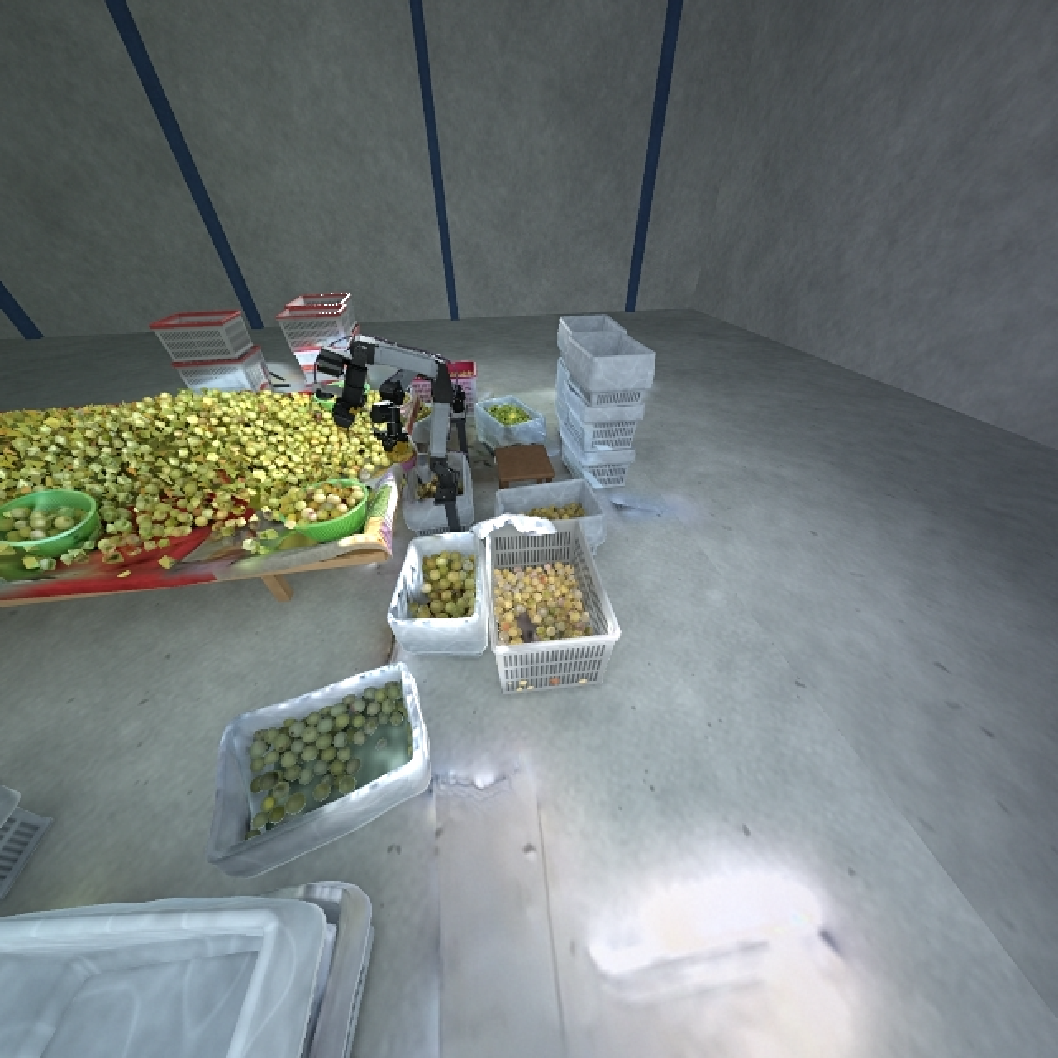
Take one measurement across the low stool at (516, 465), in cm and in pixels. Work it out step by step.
Physical size ≈ 25.7 cm
Opposite edges: (497, 469), (550, 461)
Size in pixels = √((550 - 497)² + (469 - 461)²) = 54 px
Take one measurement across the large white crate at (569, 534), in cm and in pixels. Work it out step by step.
Physical size ≈ 36.4 cm
Opposite edges: (487, 612), (608, 598)
Size in pixels = √((608 - 487)² + (612 - 598)²) = 122 px
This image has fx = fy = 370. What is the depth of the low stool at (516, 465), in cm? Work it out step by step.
Distance = focal length · physical size / size in pixels = 370 · 25.7 / 54 = 176.1 cm
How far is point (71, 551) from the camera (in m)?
1.151
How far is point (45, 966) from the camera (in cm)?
56.7
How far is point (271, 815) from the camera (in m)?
0.828
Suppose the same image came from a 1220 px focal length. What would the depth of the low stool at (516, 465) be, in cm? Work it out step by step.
Distance = focal length · physical size / size in pixels = 1220 · 25.7 / 54 = 580.6 cm
